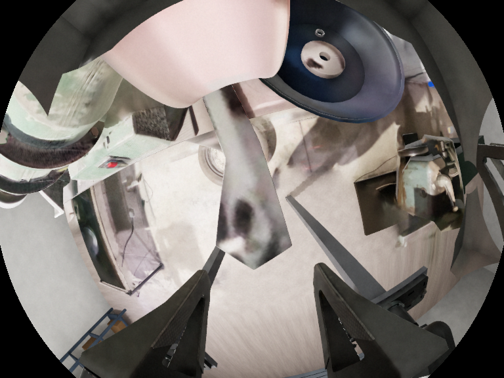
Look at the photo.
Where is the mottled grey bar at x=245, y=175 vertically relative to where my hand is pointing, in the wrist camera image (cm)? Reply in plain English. I'd say 2.1 centimeters up.
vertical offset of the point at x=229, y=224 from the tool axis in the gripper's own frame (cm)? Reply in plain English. The TCP, moving up or down in the gripper frame to center on the point at x=229, y=224, needs to go 2.9 centimeters down.
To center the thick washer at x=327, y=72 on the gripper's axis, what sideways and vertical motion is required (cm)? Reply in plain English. Slide 7.7 centimeters to the right and 13.6 centimeters up.
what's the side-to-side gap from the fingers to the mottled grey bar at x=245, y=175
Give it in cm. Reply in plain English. Something like 1.3 centimeters to the left.
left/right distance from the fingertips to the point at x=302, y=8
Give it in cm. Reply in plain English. For the point at x=302, y=8: 5.7 centimeters to the right.
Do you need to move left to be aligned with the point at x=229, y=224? Yes
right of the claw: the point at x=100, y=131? No
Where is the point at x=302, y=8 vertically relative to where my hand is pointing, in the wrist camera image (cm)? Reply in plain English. Estimate: 23.4 centimeters up.
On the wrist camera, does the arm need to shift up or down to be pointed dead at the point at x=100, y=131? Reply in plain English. That's a move up.
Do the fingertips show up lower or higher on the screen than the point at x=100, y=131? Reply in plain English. In the picture, the fingertips appear lower than the point at x=100, y=131.
